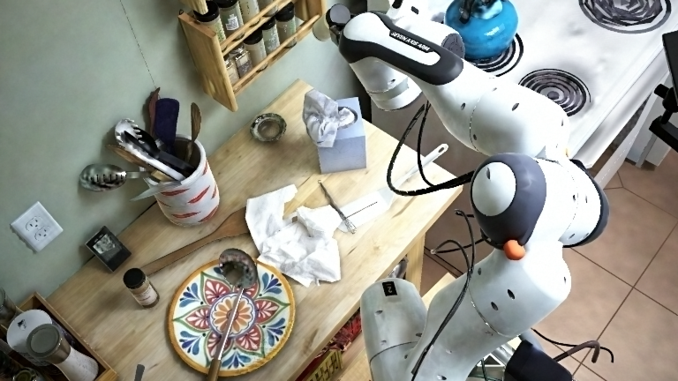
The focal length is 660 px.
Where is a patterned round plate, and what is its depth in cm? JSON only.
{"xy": [273, 309], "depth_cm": 140.4}
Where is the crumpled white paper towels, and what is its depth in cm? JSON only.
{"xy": [296, 242], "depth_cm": 148.5}
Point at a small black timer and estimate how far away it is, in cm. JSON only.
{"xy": [105, 248], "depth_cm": 146.0}
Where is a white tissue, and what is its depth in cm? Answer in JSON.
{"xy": [318, 104], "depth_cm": 151.5}
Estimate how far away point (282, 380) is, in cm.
133.0
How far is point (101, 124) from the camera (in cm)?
131.2
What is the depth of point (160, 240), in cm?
152.3
